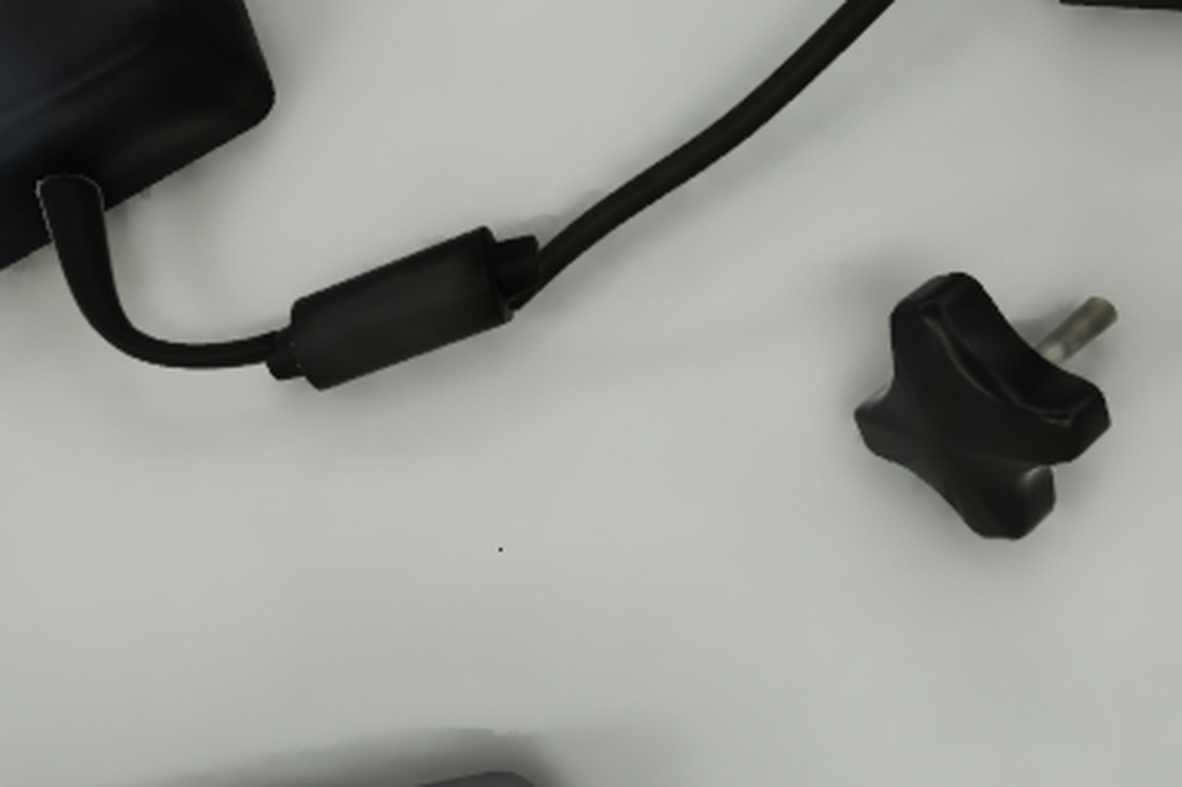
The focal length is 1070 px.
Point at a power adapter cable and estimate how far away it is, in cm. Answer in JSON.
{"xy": [399, 307], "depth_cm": 18.8}
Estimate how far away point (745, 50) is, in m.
0.202
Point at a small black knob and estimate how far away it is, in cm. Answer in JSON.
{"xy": [990, 457], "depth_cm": 15.2}
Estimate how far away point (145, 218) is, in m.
0.230
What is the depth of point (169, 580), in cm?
21.0
